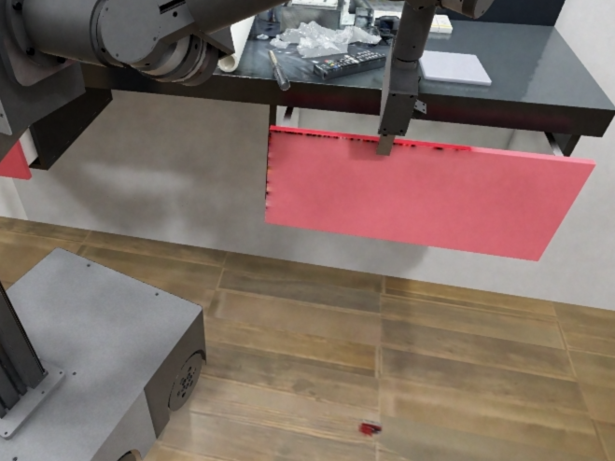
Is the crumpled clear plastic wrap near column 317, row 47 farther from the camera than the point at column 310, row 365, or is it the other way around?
the point at column 310, row 365

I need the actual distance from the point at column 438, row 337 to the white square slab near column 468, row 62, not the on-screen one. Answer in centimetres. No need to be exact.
97 cm

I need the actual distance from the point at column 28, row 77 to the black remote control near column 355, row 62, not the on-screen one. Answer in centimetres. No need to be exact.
62 cm

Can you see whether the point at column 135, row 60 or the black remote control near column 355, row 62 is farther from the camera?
the black remote control near column 355, row 62

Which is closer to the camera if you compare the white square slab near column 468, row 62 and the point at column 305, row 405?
the white square slab near column 468, row 62

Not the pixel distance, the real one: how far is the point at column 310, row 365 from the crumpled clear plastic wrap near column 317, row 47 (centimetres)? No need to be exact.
98 cm

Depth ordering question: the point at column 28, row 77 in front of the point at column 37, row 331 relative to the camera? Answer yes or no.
yes

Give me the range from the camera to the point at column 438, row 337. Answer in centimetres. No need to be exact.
171 cm

